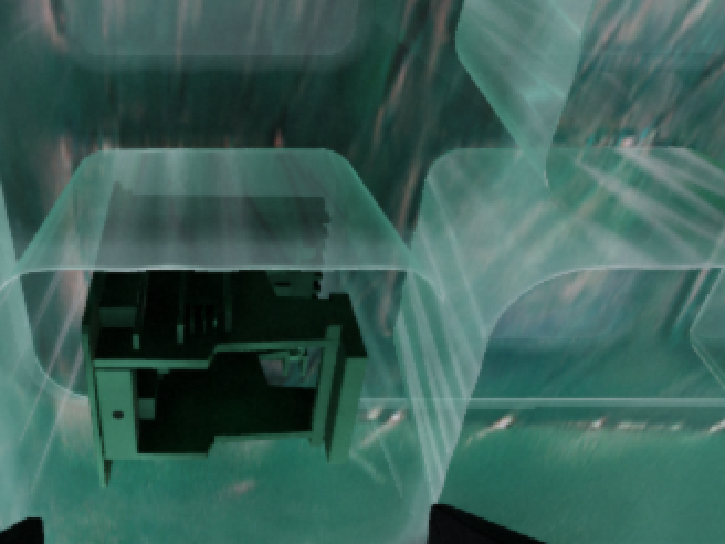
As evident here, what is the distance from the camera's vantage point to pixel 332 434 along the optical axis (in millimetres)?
145

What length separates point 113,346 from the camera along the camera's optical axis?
0.405 feet

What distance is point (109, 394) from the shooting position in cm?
12.5

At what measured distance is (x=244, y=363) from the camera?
16.7cm

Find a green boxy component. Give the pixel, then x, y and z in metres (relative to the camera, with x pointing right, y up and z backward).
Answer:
(182, 379), at (-0.048, -0.028, -0.158)

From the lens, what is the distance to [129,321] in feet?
0.420

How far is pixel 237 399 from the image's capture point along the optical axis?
15.6 centimetres
